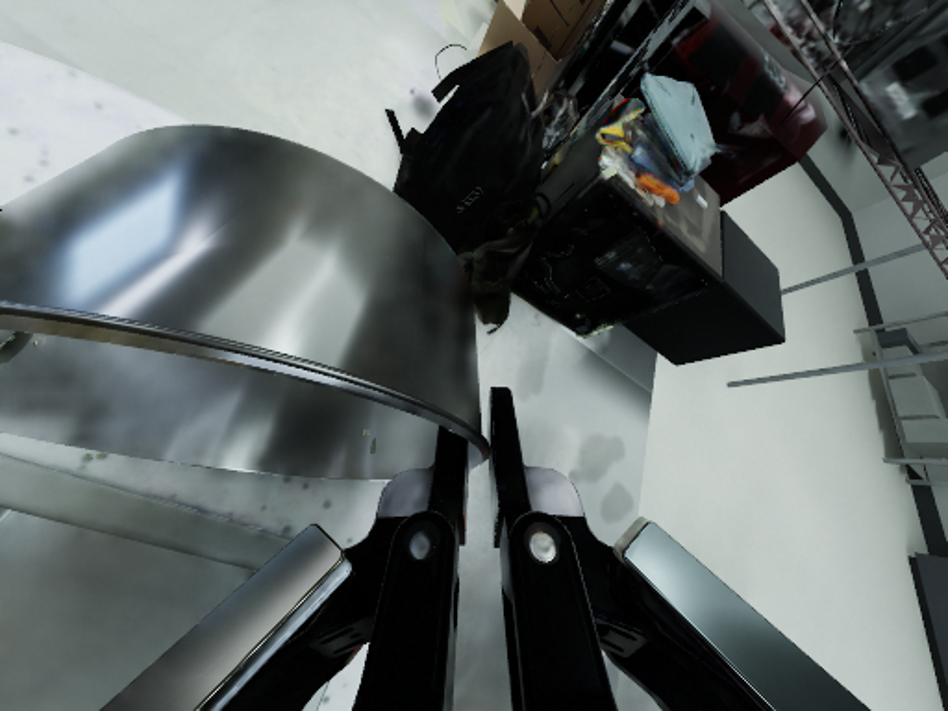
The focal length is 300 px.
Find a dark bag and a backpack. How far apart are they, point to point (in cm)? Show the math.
Dark bag: pixel (491, 256), depth ≈ 73.7 cm
Backpack: pixel (498, 100), depth ≈ 53.9 cm
Offset in the image plane ≈ 21.7 cm
Depth offset = 73.7 − 53.9 = 19.8 cm
Straight-line distance = √(offset in the image plane² + depth offset²) = √(21.7² + 19.8²) = 29.4 cm
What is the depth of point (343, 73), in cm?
90.8
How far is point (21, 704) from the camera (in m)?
0.132
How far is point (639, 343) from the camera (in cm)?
123.1
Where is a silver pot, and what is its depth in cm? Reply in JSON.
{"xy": [141, 247], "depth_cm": 4.0}
